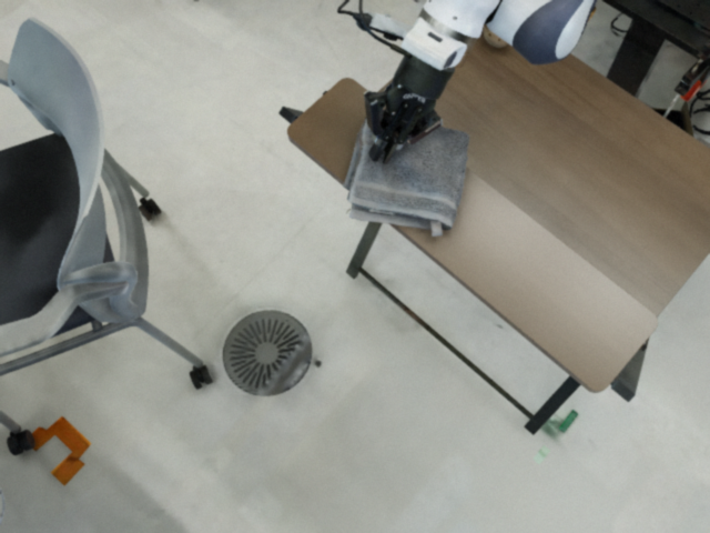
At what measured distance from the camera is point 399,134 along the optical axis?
1.115 meters

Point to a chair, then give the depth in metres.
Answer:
(41, 252), 1.531 metres

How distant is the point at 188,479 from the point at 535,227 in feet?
3.660

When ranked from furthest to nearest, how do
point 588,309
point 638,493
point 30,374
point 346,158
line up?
point 30,374 → point 638,493 → point 346,158 → point 588,309

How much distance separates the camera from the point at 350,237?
2059 mm

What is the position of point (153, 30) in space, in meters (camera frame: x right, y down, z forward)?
(-0.632, -0.740, 2.351)

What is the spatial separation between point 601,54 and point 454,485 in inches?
53.91

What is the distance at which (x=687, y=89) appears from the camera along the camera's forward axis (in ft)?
4.531

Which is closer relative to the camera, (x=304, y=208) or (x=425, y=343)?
(x=425, y=343)

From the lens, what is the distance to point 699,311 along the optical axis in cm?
195.8

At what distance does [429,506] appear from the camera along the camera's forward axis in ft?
5.832

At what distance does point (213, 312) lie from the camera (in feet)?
6.492

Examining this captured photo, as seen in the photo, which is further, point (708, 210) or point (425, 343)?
point (425, 343)

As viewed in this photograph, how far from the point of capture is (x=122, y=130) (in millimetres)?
2207

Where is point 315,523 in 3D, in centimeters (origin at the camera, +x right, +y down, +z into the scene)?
(-9.3, 60.6, 176.7)

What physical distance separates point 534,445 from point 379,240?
0.667 meters

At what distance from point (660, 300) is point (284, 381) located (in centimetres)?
98.7

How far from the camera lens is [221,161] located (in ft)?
7.086
